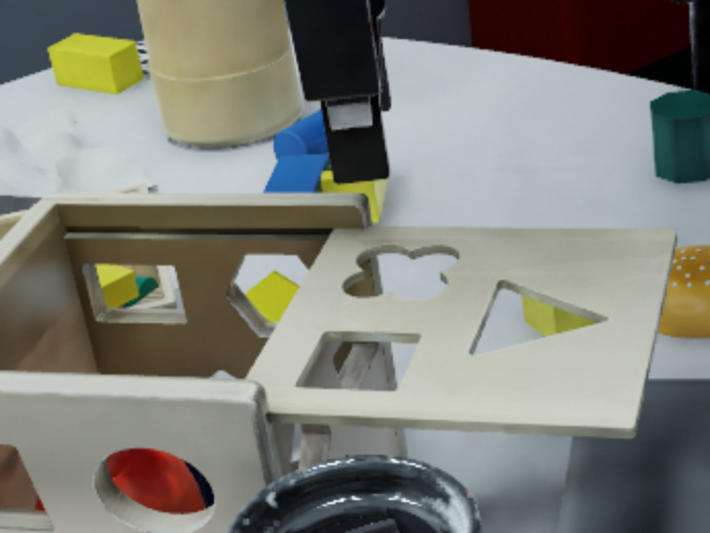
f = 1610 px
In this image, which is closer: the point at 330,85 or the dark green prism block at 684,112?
point at 330,85

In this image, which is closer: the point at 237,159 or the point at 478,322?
point at 478,322

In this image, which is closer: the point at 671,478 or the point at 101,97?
point at 671,478

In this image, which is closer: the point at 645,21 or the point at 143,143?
point at 143,143

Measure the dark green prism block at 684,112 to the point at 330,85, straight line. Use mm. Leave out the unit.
381

